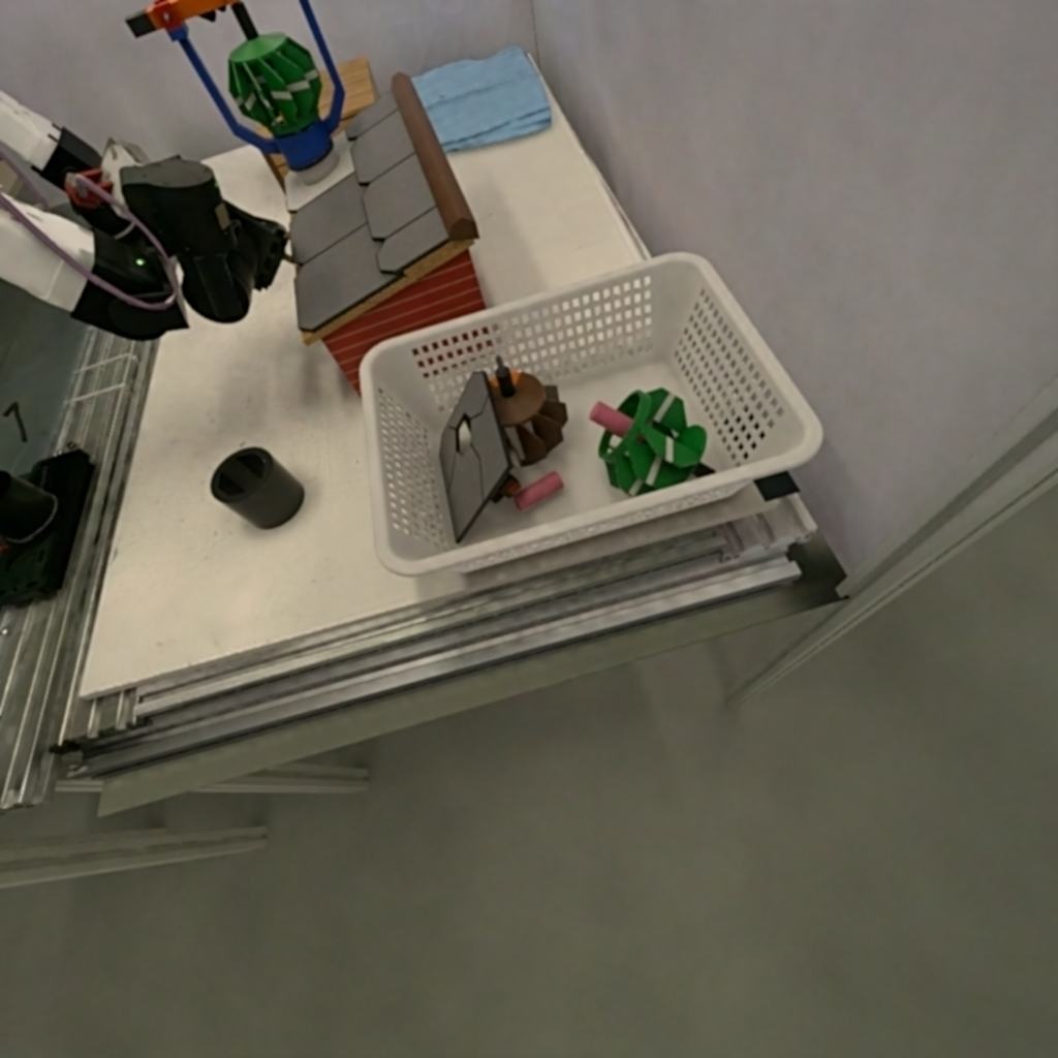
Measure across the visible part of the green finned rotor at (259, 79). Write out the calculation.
Actual size ≈ 9.5 cm
Edges: (238, 108), (290, 38)
Size in pixels = sqrt((290 - 238)^2 + (108 - 38)^2) = 87 px
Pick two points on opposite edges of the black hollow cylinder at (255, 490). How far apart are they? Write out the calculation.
Actual size ≈ 6.9 cm
Edges: (234, 513), (281, 464)
Size in pixels = sqrt((281 - 234)^2 + (513 - 464)^2) = 68 px
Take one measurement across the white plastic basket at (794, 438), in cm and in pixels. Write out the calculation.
Actual size ≈ 35.0 cm
Edges: (369, 476), (771, 352)
Size in pixels = sqrt((771 - 369)^2 + (476 - 352)^2) = 421 px
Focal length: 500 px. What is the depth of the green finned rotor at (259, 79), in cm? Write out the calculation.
Distance = focal length * actual size / size in pixels = 500 * 9.5 / 87 = 54.6 cm
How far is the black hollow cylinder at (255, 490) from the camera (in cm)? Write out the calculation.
Distance = focal length * actual size / size in pixels = 500 * 6.9 / 68 = 50.7 cm
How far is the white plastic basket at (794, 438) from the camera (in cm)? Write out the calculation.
Distance = focal length * actual size / size in pixels = 500 * 35.0 / 421 = 41.6 cm
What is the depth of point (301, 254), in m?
0.587
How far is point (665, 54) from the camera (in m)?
0.535
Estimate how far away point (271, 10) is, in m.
0.926
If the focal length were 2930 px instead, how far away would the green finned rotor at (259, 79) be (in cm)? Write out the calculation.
Distance = focal length * actual size / size in pixels = 2930 * 9.5 / 87 = 319.9 cm
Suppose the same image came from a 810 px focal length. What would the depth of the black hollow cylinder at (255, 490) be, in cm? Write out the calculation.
Distance = focal length * actual size / size in pixels = 810 * 6.9 / 68 = 82.2 cm
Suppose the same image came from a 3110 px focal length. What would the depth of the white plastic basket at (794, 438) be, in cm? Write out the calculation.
Distance = focal length * actual size / size in pixels = 3110 * 35.0 / 421 = 258.6 cm
